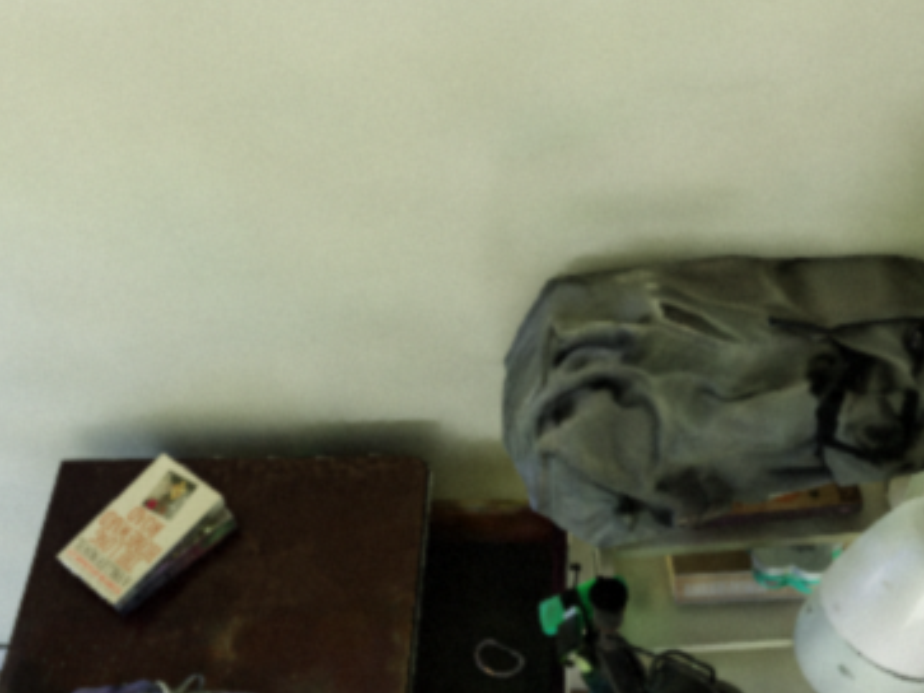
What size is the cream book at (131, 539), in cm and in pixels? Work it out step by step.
Real size ≈ 17.9 cm
Edge pixels: (88, 583), (194, 476)
Size in the image = √((194 − 88)² + (583 − 476)²) = 151 px
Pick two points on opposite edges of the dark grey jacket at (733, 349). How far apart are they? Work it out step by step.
Real size ≈ 25.6 cm
Edge pixels: (721, 255), (754, 504)
Size in the image = √((754 − 721)² + (504 − 255)²) = 251 px
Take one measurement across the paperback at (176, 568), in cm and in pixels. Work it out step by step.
Real size ≈ 14.5 cm
Edge pixels: (143, 601), (231, 515)
Size in the image = √((231 − 143)² + (601 − 515)²) = 123 px
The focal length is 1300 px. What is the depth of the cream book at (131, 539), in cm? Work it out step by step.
Distance from the camera = focal length × real size ÷ size in the image = 1300 × 17.9 ÷ 151 = 154.1 cm
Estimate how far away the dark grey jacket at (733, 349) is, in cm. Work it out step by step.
Distance from the camera = focal length × real size ÷ size in the image = 1300 × 25.6 ÷ 251 = 132.6 cm
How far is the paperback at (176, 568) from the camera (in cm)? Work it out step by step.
Distance from the camera = focal length × real size ÷ size in the image = 1300 × 14.5 ÷ 123 = 153.3 cm
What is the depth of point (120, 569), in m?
1.53
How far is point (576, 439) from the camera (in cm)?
123.6
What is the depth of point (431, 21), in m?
1.15
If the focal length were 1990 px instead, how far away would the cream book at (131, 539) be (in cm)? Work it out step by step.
Distance from the camera = focal length × real size ÷ size in the image = 1990 × 17.9 ÷ 151 = 235.9 cm
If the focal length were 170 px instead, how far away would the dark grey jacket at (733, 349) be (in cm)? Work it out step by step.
Distance from the camera = focal length × real size ÷ size in the image = 170 × 25.6 ÷ 251 = 17.3 cm
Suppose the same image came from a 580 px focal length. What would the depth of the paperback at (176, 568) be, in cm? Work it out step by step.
Distance from the camera = focal length × real size ÷ size in the image = 580 × 14.5 ÷ 123 = 68.4 cm
